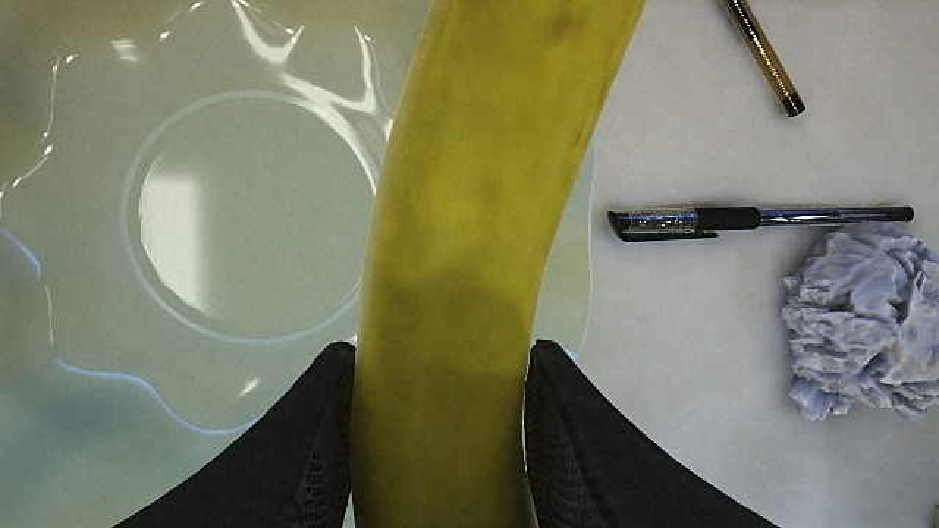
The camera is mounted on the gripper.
Q: which way in the cam pic up or down so the jaws face the amber gel pen @ (x=763, y=60)
A: up
Q: Is the crumpled paper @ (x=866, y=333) inside 0.5 metres of the manipulator's finger tips?
A: Yep.
Q: State the lateral offset of the amber gel pen @ (x=763, y=60) with respect to the gripper tips. Use m.
A: right 0.138
Q: Still short of the amber gel pen @ (x=763, y=60) after the jaws advance 0.2 metres straight ahead?
A: Nope.
